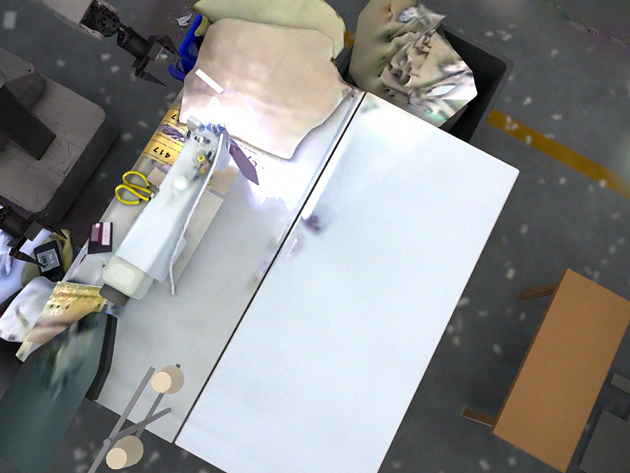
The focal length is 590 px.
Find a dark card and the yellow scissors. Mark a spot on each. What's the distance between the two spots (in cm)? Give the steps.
Dark card: pixel (98, 231), depth ≈ 176.3 cm
Yellow scissors: pixel (122, 200), depth ≈ 177.8 cm
Difference in the image plane ≈ 11.3 cm
Depth difference = 177.8 − 176.3 = 1.5 cm
Straight-line distance = √(difference in the image plane² + depth difference²) = √(11.3² + 1.5²) = 11.4 cm
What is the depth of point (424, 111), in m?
2.022
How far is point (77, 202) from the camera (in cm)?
255.3
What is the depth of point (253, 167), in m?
1.625
